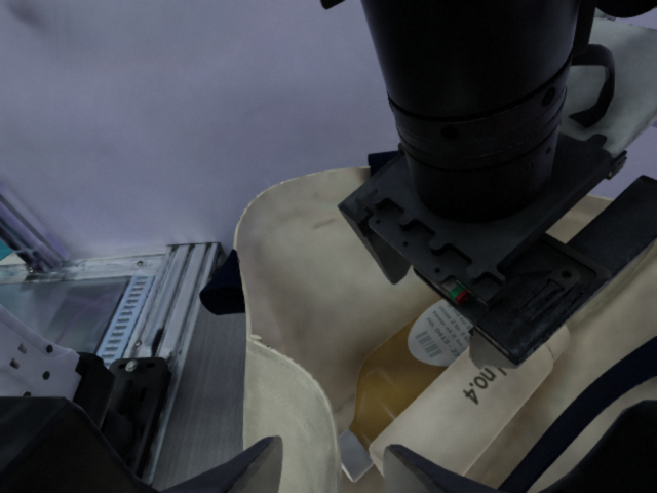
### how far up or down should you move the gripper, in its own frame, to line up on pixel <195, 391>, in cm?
22 cm down

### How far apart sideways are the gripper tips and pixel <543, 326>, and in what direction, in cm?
8 cm to the right

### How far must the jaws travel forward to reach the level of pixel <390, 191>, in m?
~0.08 m

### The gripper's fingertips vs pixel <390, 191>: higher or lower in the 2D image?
lower

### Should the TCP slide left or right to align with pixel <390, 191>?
right

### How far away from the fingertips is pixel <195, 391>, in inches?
~14 in

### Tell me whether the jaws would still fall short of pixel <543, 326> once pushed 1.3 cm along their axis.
yes

